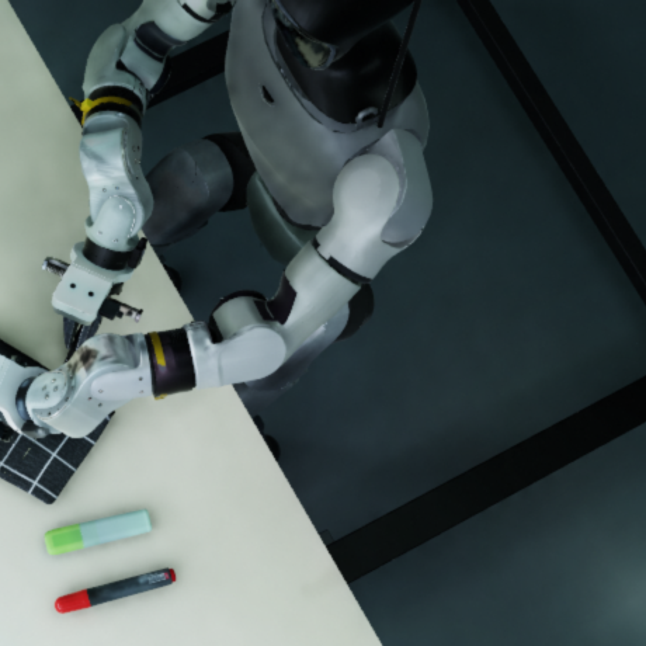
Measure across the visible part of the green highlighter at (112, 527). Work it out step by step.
Actual size ≈ 7.3 cm
Edge pixels: (81, 535), (149, 519)
Apparent size = √((149 − 81)² + (535 − 519)²) = 70 px
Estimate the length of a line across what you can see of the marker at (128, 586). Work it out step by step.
Actual size ≈ 9.3 cm
Edge pixels: (88, 597), (175, 574)
Apparent size = √((175 − 88)² + (597 − 574)²) = 90 px
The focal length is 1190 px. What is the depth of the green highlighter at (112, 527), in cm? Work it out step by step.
Distance = focal length × actual size ÷ apparent size = 1190 × 7.3 ÷ 70 = 124.1 cm
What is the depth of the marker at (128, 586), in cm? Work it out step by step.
Distance = focal length × actual size ÷ apparent size = 1190 × 9.3 ÷ 90 = 123.0 cm
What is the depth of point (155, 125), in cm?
224.0
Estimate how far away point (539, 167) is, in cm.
233.1
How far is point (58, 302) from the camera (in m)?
1.17
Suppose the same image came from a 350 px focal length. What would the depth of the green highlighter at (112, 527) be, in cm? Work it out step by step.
Distance = focal length × actual size ÷ apparent size = 350 × 7.3 ÷ 70 = 36.5 cm
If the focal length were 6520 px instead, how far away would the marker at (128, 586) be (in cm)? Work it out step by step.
Distance = focal length × actual size ÷ apparent size = 6520 × 9.3 ÷ 90 = 673.7 cm
